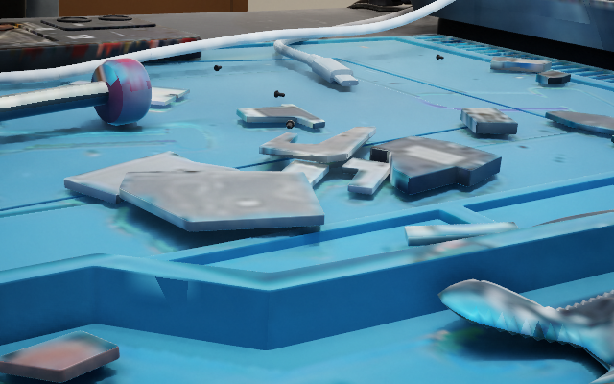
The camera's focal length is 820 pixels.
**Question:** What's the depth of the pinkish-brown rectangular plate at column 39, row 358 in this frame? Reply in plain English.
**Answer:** Close to 105 millimetres.

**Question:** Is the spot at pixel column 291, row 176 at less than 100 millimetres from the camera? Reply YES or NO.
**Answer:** NO

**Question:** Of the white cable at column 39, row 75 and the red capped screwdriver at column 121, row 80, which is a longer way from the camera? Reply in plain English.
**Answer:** The farther one is the white cable.

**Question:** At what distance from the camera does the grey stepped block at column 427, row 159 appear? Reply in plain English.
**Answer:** 191 millimetres.

